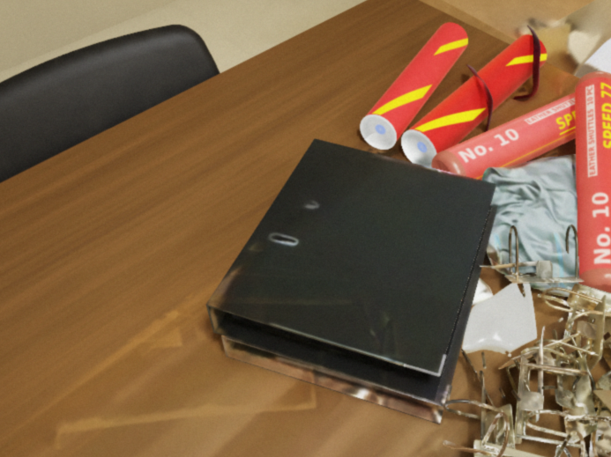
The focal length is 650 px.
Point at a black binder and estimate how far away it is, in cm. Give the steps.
Location: (361, 297)
Edge pixels: (254, 230), (466, 292)
Span in the image = √((466 - 254)² + (292 - 230)²) = 221 px
True span ≈ 28.3 cm
Distance from the camera = focal length × true span / span in the image = 650 × 28.3 / 221 = 83.2 cm
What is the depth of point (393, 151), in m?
1.132
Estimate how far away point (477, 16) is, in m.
1.693
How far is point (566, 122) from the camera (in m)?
1.111
